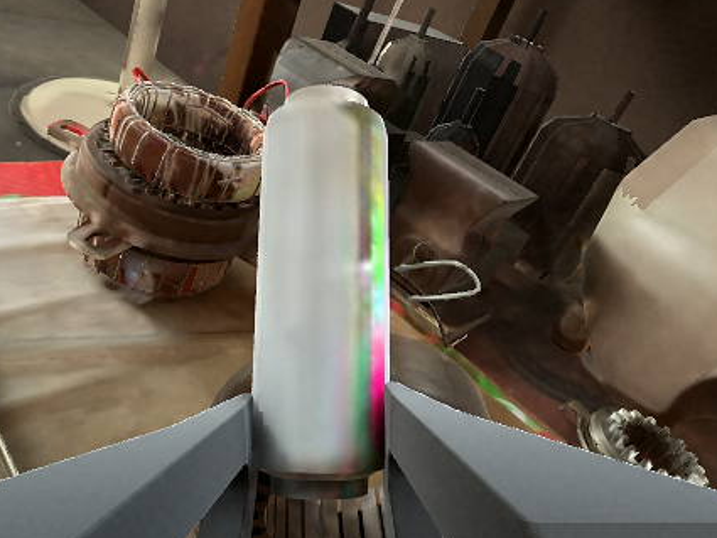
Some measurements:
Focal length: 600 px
I need to know: is the white thread roll at pixel (x=306, y=201) nearer the camera than the brown wound stator at pixel (x=172, y=177) is?

Yep

quick check: point (x=348, y=267) or point (x=61, y=370) closer to cam?

Point (x=348, y=267)

Can you tell if point (x=432, y=24) is closer to the camera than point (x=655, y=167)?

Nope

